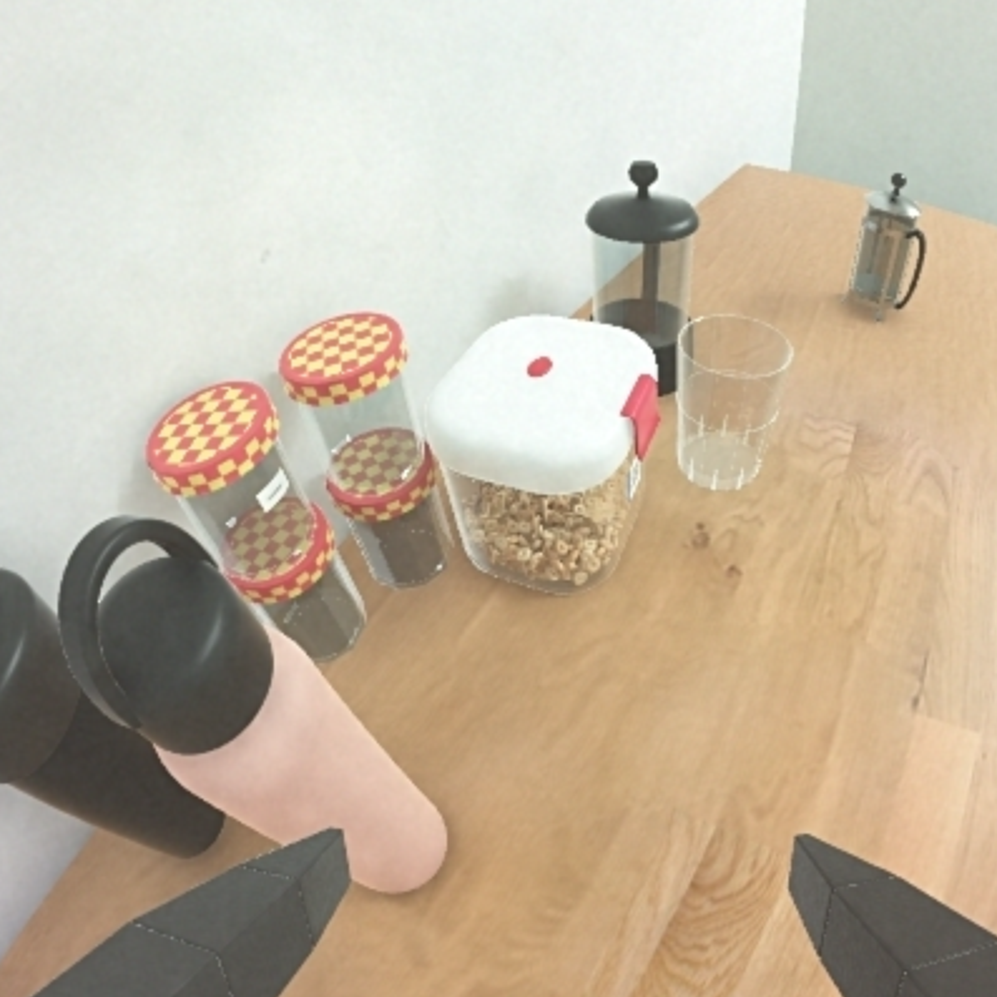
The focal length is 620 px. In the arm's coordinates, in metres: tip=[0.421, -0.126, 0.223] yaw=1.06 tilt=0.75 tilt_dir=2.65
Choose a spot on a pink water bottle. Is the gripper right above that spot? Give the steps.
Pink water bottle: pixel (300, 729)
Where the gripper would land: (594, 940)
Offset right in the image: about -0.088 m
Offset up in the image: about 0.048 m
Image right, in the arm's axes = (cos(yaw), sin(yaw)) = (cos(1.06), sin(1.06)) = (0.489, 0.872)
Image up, in the arm's axes = (-sin(yaw), cos(yaw)) = (-0.872, 0.489)
Move = offset right * image right + offset up * image up = -0.088 * (0.489, 0.872) + 0.048 * (-0.872, 0.489) = (-0.085, -0.053) m
Target = tip + move = (0.421, -0.126) + (-0.085, -0.053) = (0.336, -0.179) m
Length of the move = sqrt((-0.085)^2 + (-0.053)^2) = 0.100 m
Lined up (within 0.02 m)? 0.100 >= 0.02, so no
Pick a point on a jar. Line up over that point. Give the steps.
Jar: pixel (390, 548)
Where the gripper would land: (594, 940)
Offset right in the image: about -0.138 m
Offset up in the image: about 0.242 m
Image right, in the arm's axes = (cos(yaw), sin(yaw)) = (cos(1.06), sin(1.06)) = (0.489, 0.872)
Image up, in the arm's axes = (-sin(yaw), cos(yaw)) = (-0.872, 0.489)
Move = offset right * image right + offset up * image up = -0.138 * (0.489, 0.872) + 0.242 * (-0.872, 0.489) = (-0.279, -0.002) m
Target = tip + move = (0.421, -0.126) + (-0.279, -0.002) = (0.142, -0.128) m
Length of the move = sqrt((-0.279)^2 + (-0.002)^2) = 0.279 m
Lined up before the move (within 0.02 m)? 0.279 >= 0.02, so no
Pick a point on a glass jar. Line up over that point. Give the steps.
Glass jar: pixel (242, 511)
Where the gripper would land: (594, 940)
Offset right in the image: about -0.180 m
Offset up in the image: about 0.178 m
Image right, in the arm's axes = (cos(yaw), sin(yaw)) = (cos(1.06), sin(1.06)) = (0.489, 0.872)
Image up, in the arm's axes = (-sin(yaw), cos(yaw)) = (-0.872, 0.489)
Move = offset right * image right + offset up * image up = -0.180 * (0.489, 0.872) + 0.178 * (-0.872, 0.489) = (-0.243, -0.070) m
Target = tip + move = (0.421, -0.126) + (-0.243, -0.070) = (0.178, -0.196) m
Length of the move = sqrt((-0.243)^2 + (-0.070)^2) = 0.253 m
Lined up before the move (within 0.02 m)? 0.253 >= 0.02, so no
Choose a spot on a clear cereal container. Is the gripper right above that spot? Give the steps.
Clear cereal container: pixel (528, 405)
Where the gripper would land: (594, 940)
Offset right in the image: about -0.036 m
Offset up in the image: about 0.280 m
Image right, in the arm's axes = (cos(yaw), sin(yaw)) = (cos(1.06), sin(1.06)) = (0.489, 0.872)
Image up, in the arm's axes = (-sin(yaw), cos(yaw)) = (-0.872, 0.489)
Move = offset right * image right + offset up * image up = -0.036 * (0.489, 0.872) + 0.280 * (-0.872, 0.489) = (-0.262, 0.106) m
Target = tip + move = (0.421, -0.126) + (-0.262, 0.106) = (0.159, -0.020) m
Length of the move = sqrt((-0.262)^2 + 0.106^2) = 0.283 m
Lined up (within 0.02 m)? 0.283 >= 0.02, so no
